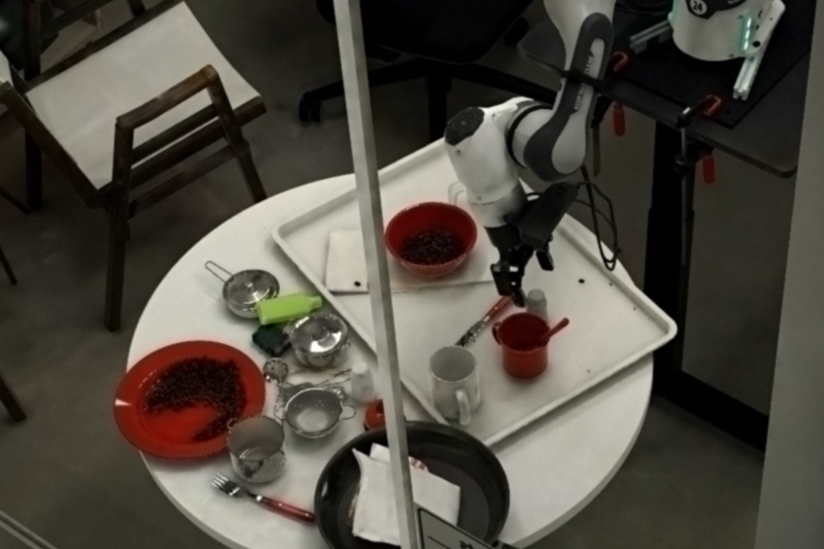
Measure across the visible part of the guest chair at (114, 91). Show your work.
Real span ~ 53.3 cm
Endpoints: (25, 149), (206, 33)
Apparent span = sqrt((206 - 25)**2 + (149 - 33)**2) = 215 px
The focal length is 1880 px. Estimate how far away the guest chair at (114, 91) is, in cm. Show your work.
Distance = focal length * real span / apparent span = 1880 * 53.3 / 215 = 466.1 cm
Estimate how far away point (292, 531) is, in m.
3.021
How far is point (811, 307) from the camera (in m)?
1.876
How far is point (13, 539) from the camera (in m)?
3.955
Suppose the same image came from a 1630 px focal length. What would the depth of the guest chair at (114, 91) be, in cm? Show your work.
Distance = focal length * real span / apparent span = 1630 * 53.3 / 215 = 404.1 cm
